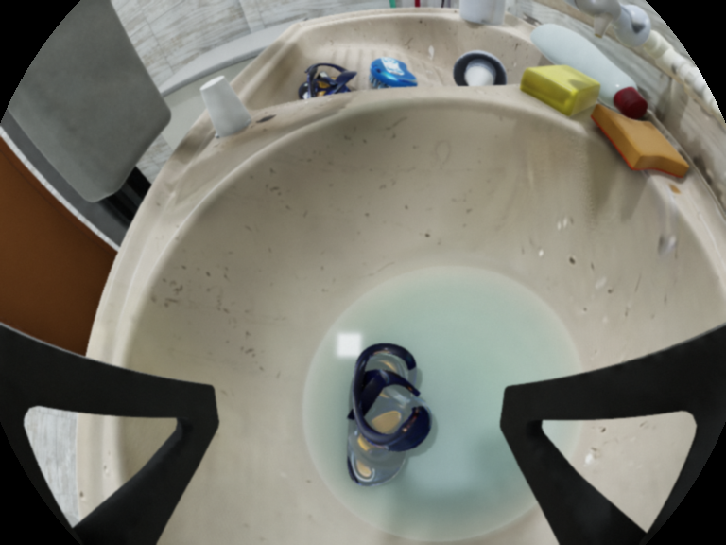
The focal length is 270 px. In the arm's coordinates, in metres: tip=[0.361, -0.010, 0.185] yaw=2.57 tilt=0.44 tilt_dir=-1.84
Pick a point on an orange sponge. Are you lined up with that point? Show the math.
Orange sponge: at (636, 151)
Going straight down, the gripper lands at: (389, 409)
Offset right in the image: about 0.209 m
Offset up in the image: about 0.138 m
Image right, in the arm's axes = (cos(yaw), sin(yaw)) = (cos(2.57), sin(2.57)) = (-0.841, 0.541)
Image up, in the arm's axes = (-sin(yaw), cos(yaw)) = (-0.541, -0.841)
Move = offset right * image right + offset up * image up = 0.209 * (-0.841, 0.541) + 0.138 * (-0.541, -0.841) = (-0.250, -0.003) m
Target = tip + move = (0.361, -0.010) + (-0.250, -0.003) = (0.111, -0.013) m
Distance to move = sqrt((-0.250)^2 + (-0.003)^2) = 0.250 m
Lined up (within 0.02 m)? 0.250 >= 0.02, so no
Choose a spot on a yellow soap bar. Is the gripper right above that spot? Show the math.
Yellow soap bar: at (565, 81)
Going straight down, the gripper lands at: (389, 409)
Offset right in the image: about 0.182 m
Offset up in the image: about 0.220 m
Image right, in the arm's axes = (cos(yaw), sin(yaw)) = (cos(2.57), sin(2.57)) = (-0.841, 0.541)
Image up, in the arm's axes = (-sin(yaw), cos(yaw)) = (-0.541, -0.841)
Move = offset right * image right + offset up * image up = 0.182 * (-0.841, 0.541) + 0.220 * (-0.541, -0.841) = (-0.272, -0.087) m
Target = tip + move = (0.361, -0.010) + (-0.272, -0.087) = (0.089, -0.097) m
Distance to move = sqrt((-0.272)^2 + (-0.087)^2) = 0.286 m
Lined up (within 0.02 m)? 0.286 >= 0.02, so no
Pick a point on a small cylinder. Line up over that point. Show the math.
Small cylinder: at (225, 97)
Going straight down, the gripper lands at: (389, 409)
Offset right in the image: about -0.115 m
Offset up in the image: about 0.217 m
Image right, in the arm's axes = (cos(yaw), sin(yaw)) = (cos(2.57), sin(2.57)) = (-0.841, 0.541)
Image up, in the arm's axes = (-sin(yaw), cos(yaw)) = (-0.541, -0.841)
Move = offset right * image right + offset up * image up = -0.115 * (-0.841, 0.541) + 0.217 * (-0.541, -0.841) = (-0.021, -0.245) m
Target = tip + move = (0.361, -0.010) + (-0.021, -0.245) = (0.340, -0.255) m
Distance to move = sqrt((-0.021)^2 + (-0.245)^2) = 0.246 m
Lined up already (within 0.02 m)? 0.246 >= 0.02, so no
